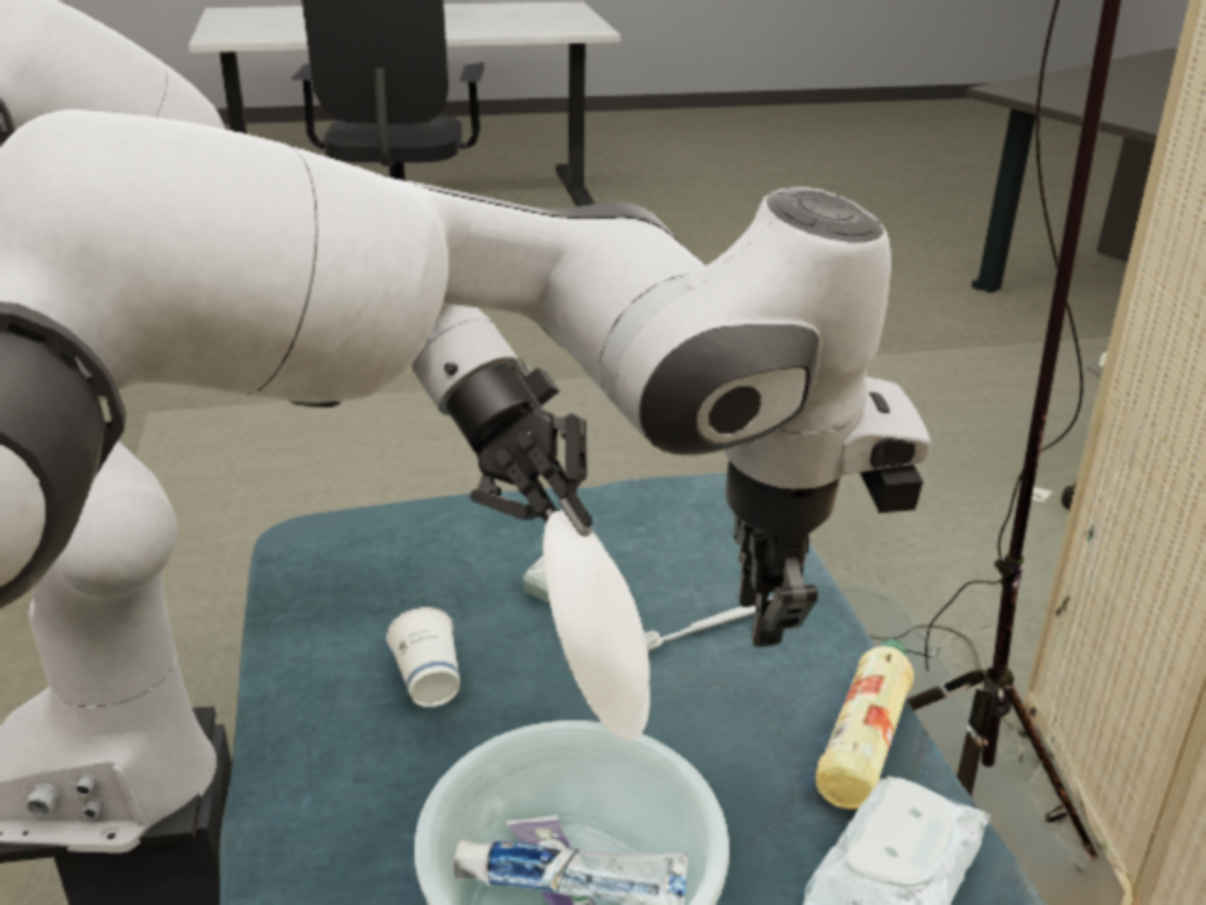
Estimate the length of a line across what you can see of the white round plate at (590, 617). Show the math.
Actual size ≈ 20.8 cm
Edge pixels: (560, 511), (636, 738)
Size in the image = √((636 - 560)² + (738 - 511)²) = 239 px
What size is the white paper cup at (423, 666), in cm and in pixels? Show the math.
Actual size ≈ 10.4 cm
Edge pixels: (416, 609), (429, 706)
Size in the image = √((429 - 416)² + (706 - 609)²) = 98 px
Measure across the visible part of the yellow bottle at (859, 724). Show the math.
Actual size ≈ 5.6 cm
Edge pixels: (838, 716), (892, 738)
Size in the image = √((892 - 838)² + (738 - 716)²) = 58 px
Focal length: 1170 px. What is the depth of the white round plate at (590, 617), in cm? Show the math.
Distance from the camera = focal length · actual size / size in the image = 1170 · 20.8 / 239 = 101.8 cm
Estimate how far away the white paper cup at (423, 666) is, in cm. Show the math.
Distance from the camera = focal length · actual size / size in the image = 1170 · 10.4 / 98 = 124.2 cm
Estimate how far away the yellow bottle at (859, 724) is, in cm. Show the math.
Distance from the camera = focal length · actual size / size in the image = 1170 · 5.6 / 58 = 113.0 cm
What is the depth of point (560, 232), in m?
0.684
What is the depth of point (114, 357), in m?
0.446
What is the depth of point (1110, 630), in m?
1.956
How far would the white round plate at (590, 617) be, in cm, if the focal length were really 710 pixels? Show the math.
Distance from the camera = focal length · actual size / size in the image = 710 · 20.8 / 239 = 61.8 cm
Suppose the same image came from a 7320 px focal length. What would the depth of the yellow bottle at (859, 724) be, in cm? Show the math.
Distance from the camera = focal length · actual size / size in the image = 7320 · 5.6 / 58 = 706.8 cm
